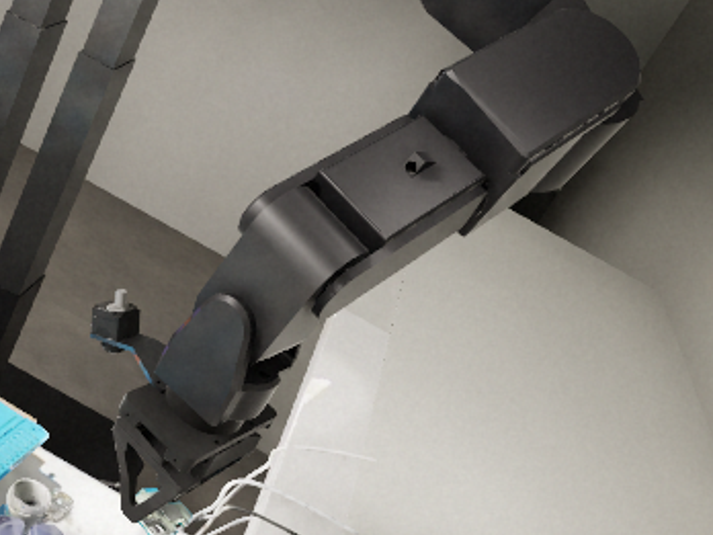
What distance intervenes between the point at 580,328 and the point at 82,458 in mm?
820

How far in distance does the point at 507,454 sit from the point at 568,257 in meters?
0.82

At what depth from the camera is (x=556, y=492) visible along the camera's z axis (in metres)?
1.13

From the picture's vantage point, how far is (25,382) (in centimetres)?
164.8

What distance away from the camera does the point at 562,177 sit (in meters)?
0.76

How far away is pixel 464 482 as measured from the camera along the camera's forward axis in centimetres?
105.1

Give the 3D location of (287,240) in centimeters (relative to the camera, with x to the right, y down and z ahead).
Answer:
(-4.0, -1.5, 58.0)

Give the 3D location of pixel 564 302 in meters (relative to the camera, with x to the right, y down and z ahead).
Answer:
(0.341, 0.058, 1.683)

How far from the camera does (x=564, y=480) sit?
1.17 metres

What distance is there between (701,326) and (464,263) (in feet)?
1.48

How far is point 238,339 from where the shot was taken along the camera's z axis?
1.950ft

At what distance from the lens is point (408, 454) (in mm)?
1042

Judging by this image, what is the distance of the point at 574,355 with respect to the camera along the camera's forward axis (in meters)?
1.51

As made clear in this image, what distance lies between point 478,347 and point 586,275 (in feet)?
1.90

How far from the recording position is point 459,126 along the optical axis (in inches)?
25.90

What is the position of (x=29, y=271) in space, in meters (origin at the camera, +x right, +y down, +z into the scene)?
(-0.408, 0.005, 1.215)

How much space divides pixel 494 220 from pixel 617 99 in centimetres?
118.0

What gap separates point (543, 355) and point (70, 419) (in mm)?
775
